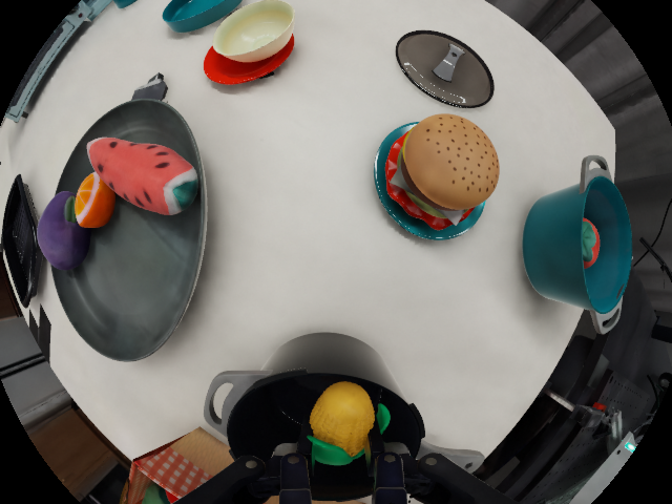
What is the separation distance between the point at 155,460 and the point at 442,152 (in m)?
0.29

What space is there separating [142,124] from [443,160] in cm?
27.3

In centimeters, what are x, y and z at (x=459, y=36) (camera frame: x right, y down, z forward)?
(14.8, -25.9, 18.9)

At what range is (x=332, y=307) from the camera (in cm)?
18.8

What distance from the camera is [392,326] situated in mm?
189

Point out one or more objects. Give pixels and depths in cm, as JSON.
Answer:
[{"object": "yellow corn", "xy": [342, 418], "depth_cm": 9.6}, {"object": "watermelon slice", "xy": [139, 172], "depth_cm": 12.9}, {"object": "toy hamburger", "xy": [441, 171], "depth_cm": 12.3}, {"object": "teal pot", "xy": [543, 231], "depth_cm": 15.3}, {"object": "lid", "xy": [460, 72], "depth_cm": 17.8}, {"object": "purple plush eggplant", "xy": [63, 224], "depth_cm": 13.3}]

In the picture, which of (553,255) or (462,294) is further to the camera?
(462,294)

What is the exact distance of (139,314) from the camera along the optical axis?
0.588 ft

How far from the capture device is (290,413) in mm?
185

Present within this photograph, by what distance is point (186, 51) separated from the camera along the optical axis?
0.608ft

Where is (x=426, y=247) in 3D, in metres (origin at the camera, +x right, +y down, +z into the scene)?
(0.073, -0.004, 0.189)

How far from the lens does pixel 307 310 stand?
18.8 centimetres

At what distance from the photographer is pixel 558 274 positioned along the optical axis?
138 millimetres

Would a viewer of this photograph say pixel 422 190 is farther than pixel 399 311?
No

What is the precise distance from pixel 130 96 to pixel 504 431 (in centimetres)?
60.8

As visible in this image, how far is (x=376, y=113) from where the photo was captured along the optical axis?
188 millimetres

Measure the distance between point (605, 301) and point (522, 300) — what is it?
0.09 m

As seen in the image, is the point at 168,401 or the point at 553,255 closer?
the point at 553,255
